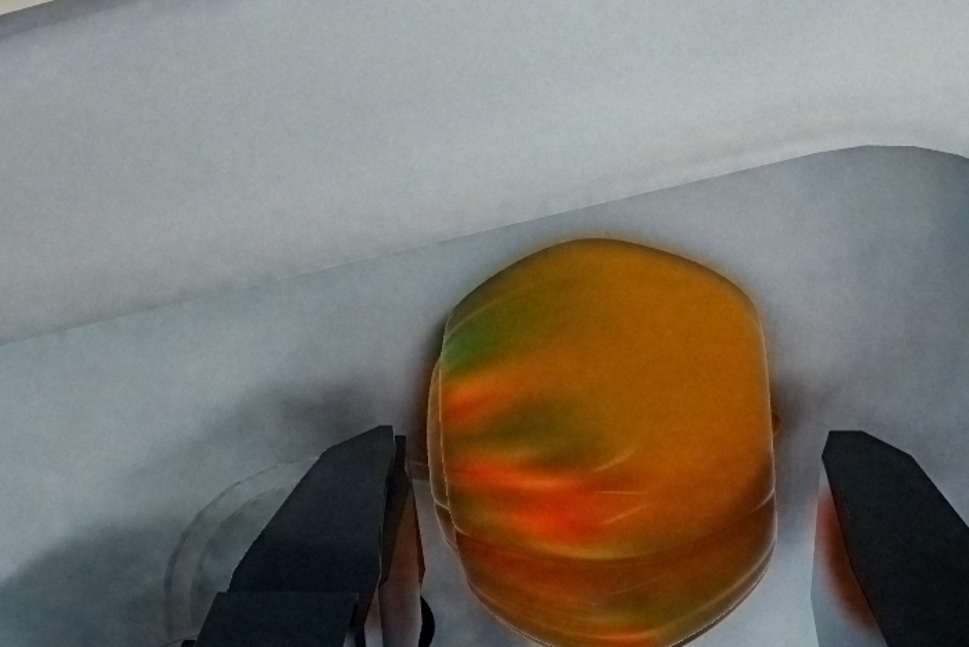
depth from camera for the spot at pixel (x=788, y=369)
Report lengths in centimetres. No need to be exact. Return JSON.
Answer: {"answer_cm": 20}
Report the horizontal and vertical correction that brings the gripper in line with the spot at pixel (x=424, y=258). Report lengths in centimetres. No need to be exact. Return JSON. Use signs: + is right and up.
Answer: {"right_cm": -3, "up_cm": 3}
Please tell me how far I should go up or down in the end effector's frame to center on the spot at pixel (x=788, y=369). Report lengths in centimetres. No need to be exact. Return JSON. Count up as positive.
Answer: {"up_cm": 1}
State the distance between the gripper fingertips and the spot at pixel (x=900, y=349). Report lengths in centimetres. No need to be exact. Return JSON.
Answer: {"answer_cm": 4}
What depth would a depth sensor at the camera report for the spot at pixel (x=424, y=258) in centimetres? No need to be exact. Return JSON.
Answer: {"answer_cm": 19}
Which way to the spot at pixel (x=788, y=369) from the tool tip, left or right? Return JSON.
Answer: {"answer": "right"}
